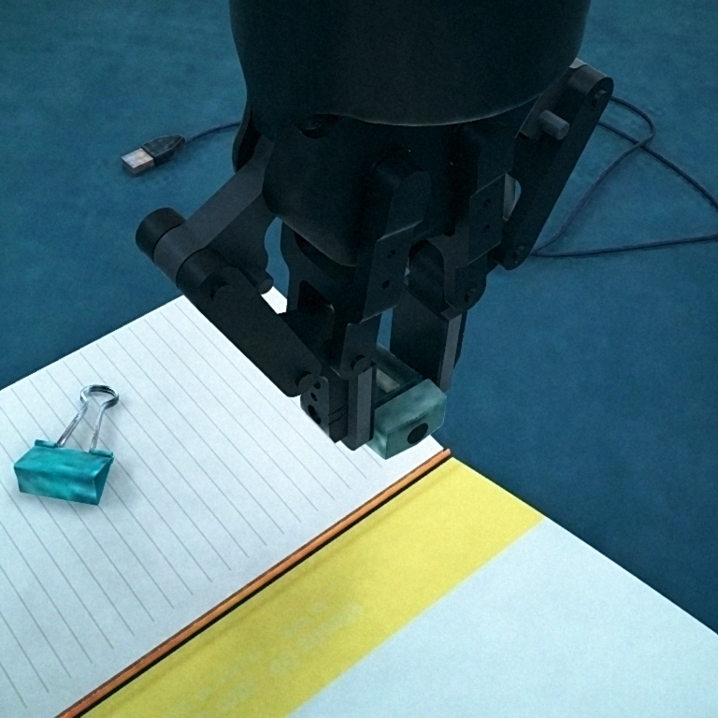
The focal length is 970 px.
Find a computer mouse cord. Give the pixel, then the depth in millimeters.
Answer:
[661, 243], 482 millimeters

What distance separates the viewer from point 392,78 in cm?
17.6

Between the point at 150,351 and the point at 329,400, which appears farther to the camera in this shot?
the point at 150,351

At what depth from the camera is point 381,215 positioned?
0.214 metres

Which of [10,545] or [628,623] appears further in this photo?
[10,545]

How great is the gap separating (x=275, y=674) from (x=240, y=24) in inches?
8.37

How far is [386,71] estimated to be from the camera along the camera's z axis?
0.175 meters

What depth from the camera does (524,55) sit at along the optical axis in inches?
7.06

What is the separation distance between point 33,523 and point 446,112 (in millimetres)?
253

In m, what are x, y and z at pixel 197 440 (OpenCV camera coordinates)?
(-0.065, 0.033, 0.391)

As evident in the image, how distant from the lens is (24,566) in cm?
35.1

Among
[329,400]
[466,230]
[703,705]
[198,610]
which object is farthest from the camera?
[198,610]

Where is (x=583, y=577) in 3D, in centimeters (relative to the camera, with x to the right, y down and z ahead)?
(7.7, 7.5, 33.4)

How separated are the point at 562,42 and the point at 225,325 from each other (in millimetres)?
90

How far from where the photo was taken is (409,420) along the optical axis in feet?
0.940

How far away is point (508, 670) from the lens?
0.308 metres

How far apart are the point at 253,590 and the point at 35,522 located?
88mm

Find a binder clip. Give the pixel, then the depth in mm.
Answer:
[51,463], 367 mm

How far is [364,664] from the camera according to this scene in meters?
0.317
